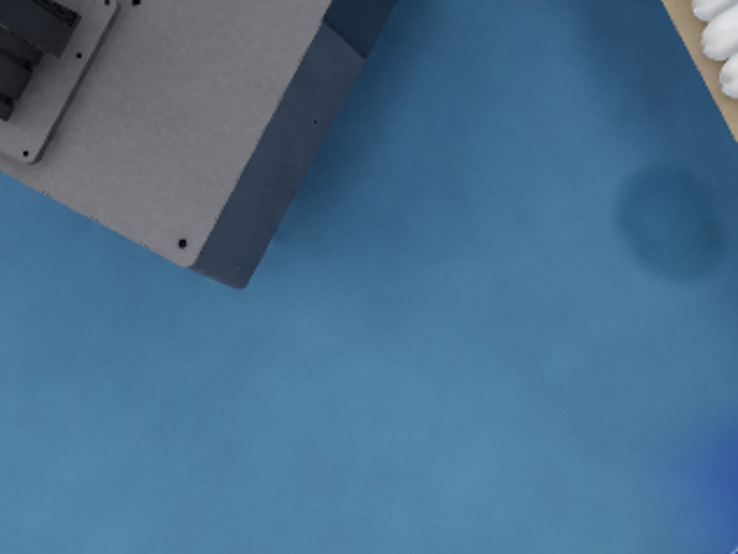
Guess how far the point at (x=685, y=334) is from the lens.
2.74 metres.
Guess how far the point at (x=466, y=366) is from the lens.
2.79 metres.
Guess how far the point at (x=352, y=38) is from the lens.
2.58 metres.
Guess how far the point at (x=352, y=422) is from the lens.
2.81 metres.
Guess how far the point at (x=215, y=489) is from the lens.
2.83 metres.
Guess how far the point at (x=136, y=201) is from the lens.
2.49 metres.
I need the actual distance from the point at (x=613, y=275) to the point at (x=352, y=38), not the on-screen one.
0.42 metres.
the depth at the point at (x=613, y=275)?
2.76 metres.
